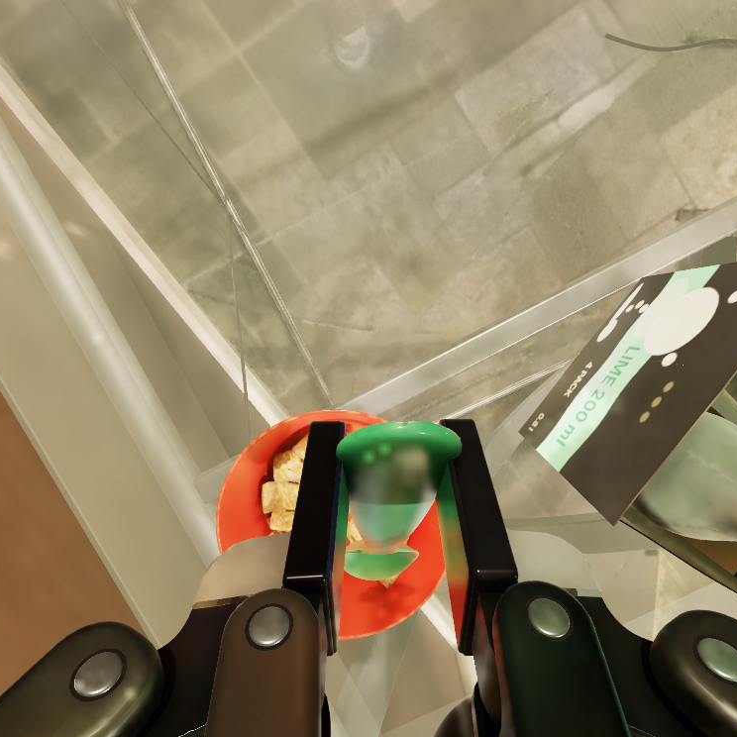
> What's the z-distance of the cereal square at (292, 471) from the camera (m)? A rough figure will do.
0.27 m
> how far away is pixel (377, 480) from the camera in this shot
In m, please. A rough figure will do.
0.09 m
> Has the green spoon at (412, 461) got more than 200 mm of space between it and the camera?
no
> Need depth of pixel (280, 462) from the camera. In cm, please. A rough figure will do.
27 cm
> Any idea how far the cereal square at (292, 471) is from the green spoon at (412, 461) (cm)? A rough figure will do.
19 cm
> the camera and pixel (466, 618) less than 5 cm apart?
no
